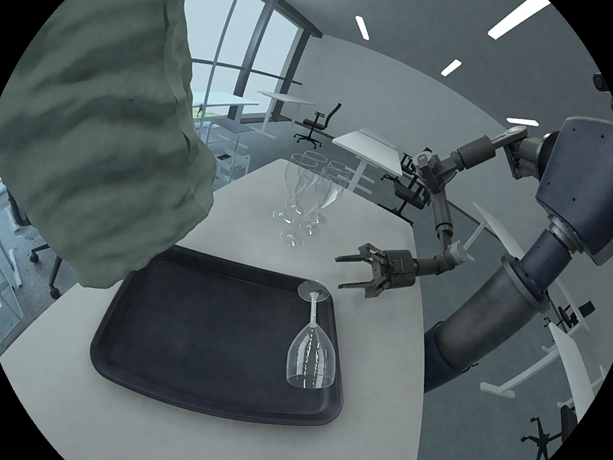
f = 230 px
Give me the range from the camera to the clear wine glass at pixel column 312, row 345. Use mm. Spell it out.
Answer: three hundred fifteen millimetres
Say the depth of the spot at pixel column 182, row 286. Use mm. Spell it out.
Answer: three hundred eighty-seven millimetres
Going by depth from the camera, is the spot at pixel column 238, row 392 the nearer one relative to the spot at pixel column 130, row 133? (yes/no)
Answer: no
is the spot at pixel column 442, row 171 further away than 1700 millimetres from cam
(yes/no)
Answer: no
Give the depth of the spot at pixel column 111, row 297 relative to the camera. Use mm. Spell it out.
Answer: two hundred ninety-nine millimetres
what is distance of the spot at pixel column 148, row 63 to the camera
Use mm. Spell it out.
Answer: eighty-one millimetres
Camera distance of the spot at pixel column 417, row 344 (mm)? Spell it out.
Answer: four hundred seventy millimetres
